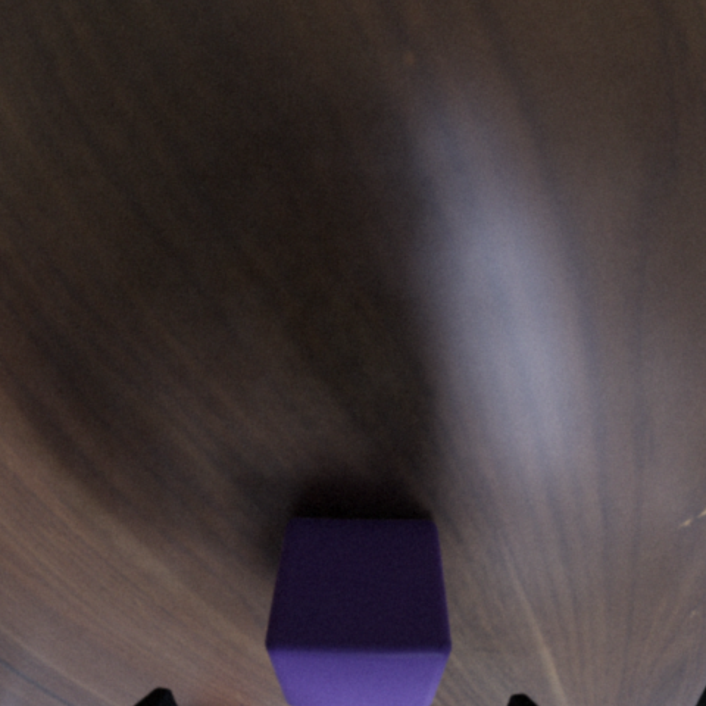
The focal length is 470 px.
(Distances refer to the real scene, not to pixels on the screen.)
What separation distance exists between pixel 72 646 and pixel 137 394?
19.2 cm

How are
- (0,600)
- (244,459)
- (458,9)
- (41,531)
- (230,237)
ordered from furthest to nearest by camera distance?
(0,600) > (41,531) > (244,459) > (230,237) > (458,9)

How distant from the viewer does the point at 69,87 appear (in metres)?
0.072

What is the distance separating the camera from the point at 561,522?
0.120 m

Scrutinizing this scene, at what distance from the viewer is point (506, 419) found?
0.341 feet

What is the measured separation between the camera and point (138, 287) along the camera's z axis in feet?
0.301

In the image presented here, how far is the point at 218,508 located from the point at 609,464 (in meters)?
0.109

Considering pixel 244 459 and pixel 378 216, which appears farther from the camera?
pixel 244 459

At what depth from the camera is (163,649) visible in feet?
0.556

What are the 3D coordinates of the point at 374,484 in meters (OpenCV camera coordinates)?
(0.005, 0.033, 0.114)

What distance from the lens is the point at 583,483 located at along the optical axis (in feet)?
0.370

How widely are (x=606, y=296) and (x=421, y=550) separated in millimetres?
75

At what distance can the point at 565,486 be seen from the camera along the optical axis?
0.372ft

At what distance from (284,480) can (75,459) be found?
0.207ft

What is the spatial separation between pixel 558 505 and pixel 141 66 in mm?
145

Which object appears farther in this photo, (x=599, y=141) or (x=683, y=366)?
(x=683, y=366)

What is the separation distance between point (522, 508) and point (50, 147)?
0.478 feet

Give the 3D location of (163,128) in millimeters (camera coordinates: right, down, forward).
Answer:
(-36, -43, 77)

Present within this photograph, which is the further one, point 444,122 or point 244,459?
point 244,459

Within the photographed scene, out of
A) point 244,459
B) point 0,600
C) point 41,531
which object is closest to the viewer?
point 244,459

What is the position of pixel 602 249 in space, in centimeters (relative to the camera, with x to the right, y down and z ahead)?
(5.0, -2.2, 8.4)

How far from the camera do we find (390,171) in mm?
80

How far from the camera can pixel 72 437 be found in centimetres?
11.2
